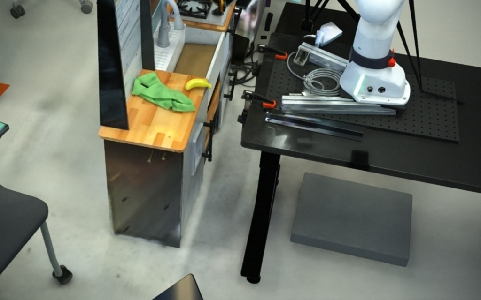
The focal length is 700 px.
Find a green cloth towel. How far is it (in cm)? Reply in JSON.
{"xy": [150, 92], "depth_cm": 244.3}
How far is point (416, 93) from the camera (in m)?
2.298
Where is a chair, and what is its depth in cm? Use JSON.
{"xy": [15, 233], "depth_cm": 211.2}
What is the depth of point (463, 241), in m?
2.841
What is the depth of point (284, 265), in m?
2.680
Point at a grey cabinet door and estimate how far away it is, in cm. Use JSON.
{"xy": [196, 160], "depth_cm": 261.4}
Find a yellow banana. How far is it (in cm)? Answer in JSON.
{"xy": [194, 81], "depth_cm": 249.1}
